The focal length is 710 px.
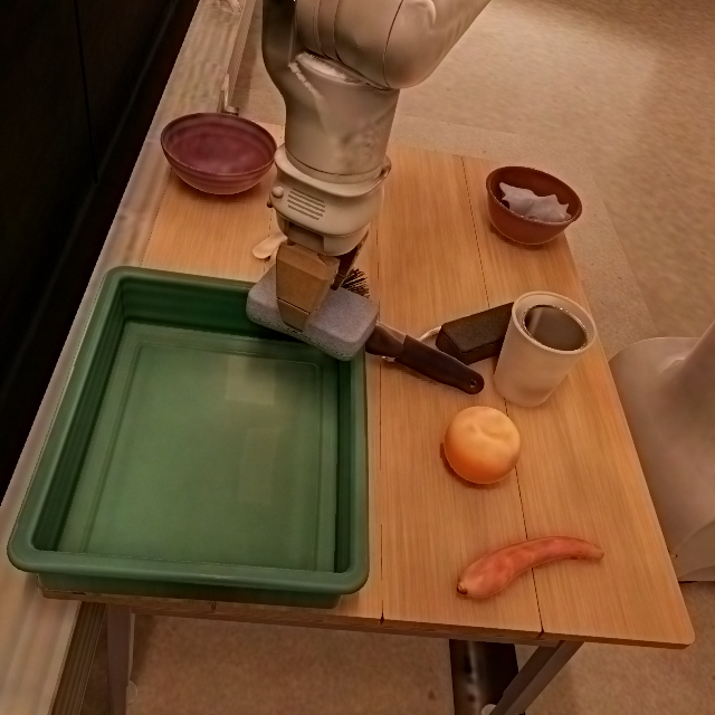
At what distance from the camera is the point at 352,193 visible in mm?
524

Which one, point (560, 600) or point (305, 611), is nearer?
point (305, 611)

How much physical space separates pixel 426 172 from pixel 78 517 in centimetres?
74.6

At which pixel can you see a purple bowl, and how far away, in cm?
(191, 145), 100.1 cm

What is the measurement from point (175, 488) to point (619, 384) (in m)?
0.84

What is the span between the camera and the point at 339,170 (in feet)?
1.70

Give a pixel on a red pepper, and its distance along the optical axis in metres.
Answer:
(492, 570), 0.625 metres

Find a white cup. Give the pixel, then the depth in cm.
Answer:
(534, 368), 74.9 cm

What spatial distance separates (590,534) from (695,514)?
418mm

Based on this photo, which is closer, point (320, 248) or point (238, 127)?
point (320, 248)

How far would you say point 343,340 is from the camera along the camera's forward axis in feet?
2.07

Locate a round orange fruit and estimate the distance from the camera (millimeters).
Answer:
(495, 446), 679 millimeters

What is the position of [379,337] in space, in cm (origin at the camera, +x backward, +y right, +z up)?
(-77.2, 2.4, 2.1)

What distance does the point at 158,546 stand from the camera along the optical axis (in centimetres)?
60.9

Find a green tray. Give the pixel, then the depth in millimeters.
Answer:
(196,432), 696 millimeters

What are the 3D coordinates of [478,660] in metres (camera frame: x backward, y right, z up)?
(-1.060, 0.181, -0.452)

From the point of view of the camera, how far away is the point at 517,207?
99.2 cm

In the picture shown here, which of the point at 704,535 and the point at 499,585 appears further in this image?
the point at 704,535

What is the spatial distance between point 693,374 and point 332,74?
2.653 ft

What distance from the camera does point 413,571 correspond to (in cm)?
64.3

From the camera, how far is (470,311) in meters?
0.91

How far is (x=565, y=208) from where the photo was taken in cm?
100.4
